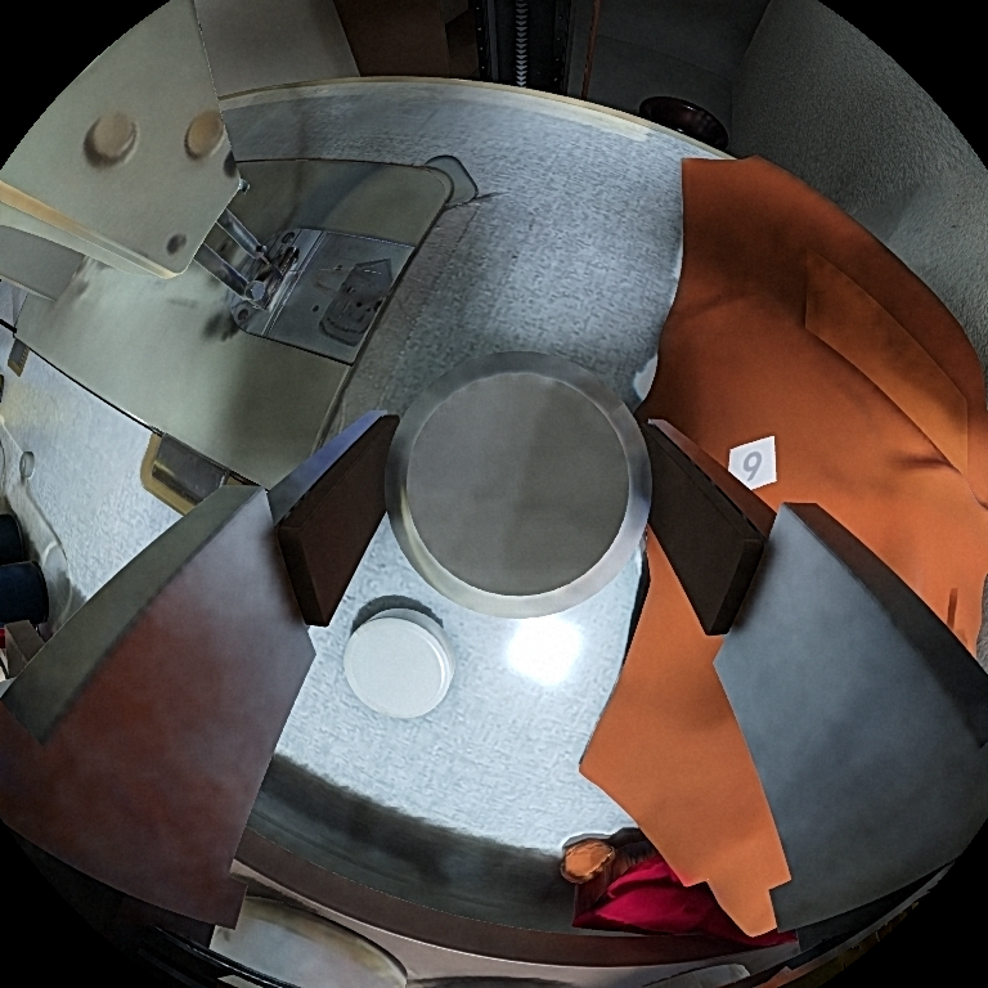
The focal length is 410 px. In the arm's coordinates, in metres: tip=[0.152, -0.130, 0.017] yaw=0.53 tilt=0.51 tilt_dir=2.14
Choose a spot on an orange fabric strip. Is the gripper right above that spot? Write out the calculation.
Orange fabric strip: at (908, 367)
Where the gripper would land: (516, 467)
Offset right in the image ≈ 0.223 m
Offset up in the image ≈ 0.071 m
Image right, in the arm's axes = (cos(yaw), sin(yaw)) = (cos(0.53), sin(0.53)) = (0.863, 0.506)
Image up, in the arm's axes = (-sin(yaw), cos(yaw)) = (-0.506, 0.863)
Move = offset right * image right + offset up * image up = 0.223 * (0.863, 0.506) + 0.071 * (-0.506, 0.863) = (0.157, 0.174) m
Goal = tip + move = (0.152, -0.130) + (0.157, 0.174) = (0.309, 0.044) m
Length of the move = sqrt(0.157^2 + 0.174^2) = 0.234 m
Lined up (within 0.02 m)? 0.234 >= 0.02, so no
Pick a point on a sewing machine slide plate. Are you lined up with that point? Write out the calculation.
Sewing machine slide plate: at (331, 310)
Where the gripper would land: (516, 467)
Offset right in the image ≈ -0.083 m
Offset up in the image ≈ 0.073 m
Image right, in the arm's axes = (cos(yaw), sin(yaw)) = (cos(0.53), sin(0.53)) = (0.863, 0.506)
Image up, in the arm's axes = (-sin(yaw), cos(yaw)) = (-0.506, 0.863)
Move = offset right * image right + offset up * image up = -0.083 * (0.863, 0.506) + 0.073 * (-0.506, 0.863) = (-0.109, 0.021) m
Goal = tip + move = (0.152, -0.130) + (-0.109, 0.021) = (0.043, -0.109) m
Length of the move = sqrt((-0.109)^2 + 0.021^2) = 0.111 m
Lined up (within 0.02 m)? 0.111 >= 0.02, so no
